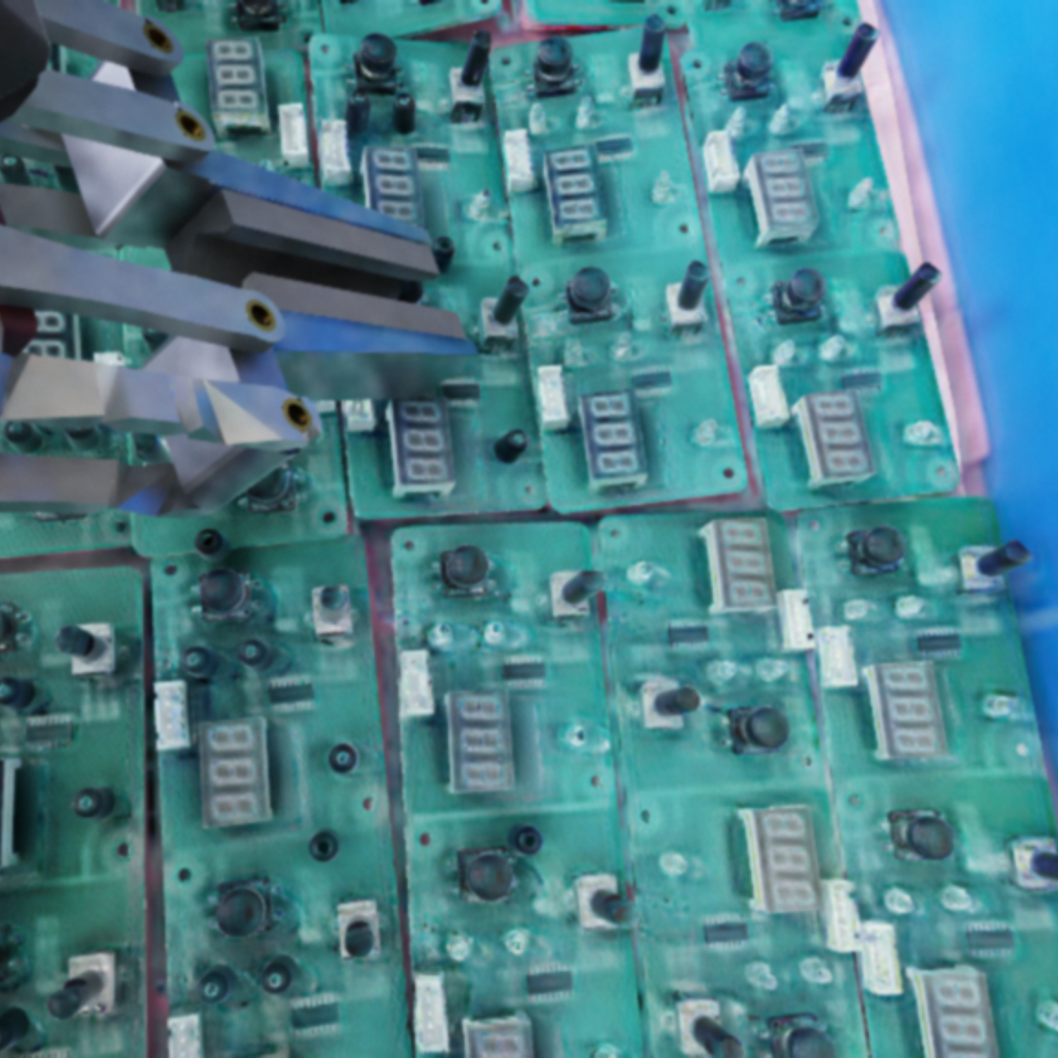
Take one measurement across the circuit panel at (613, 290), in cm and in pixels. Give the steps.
Physical size ≈ 13.0 cm
Edges: (570, 37), (650, 503)
Size in pixels = √((650 − 570)² + (503 − 37)²) = 473 px
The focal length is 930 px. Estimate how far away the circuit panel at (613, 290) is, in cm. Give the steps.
Depth = focal length × physical size / size in pixels = 930 × 13.0 / 473 = 25.6 cm
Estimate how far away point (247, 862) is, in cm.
21.0
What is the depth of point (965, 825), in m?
0.226
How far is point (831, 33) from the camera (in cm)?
27.5
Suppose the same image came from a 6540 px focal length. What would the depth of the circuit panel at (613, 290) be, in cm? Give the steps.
Depth = focal length × physical size / size in pixels = 6540 × 13.0 / 473 = 179.7 cm
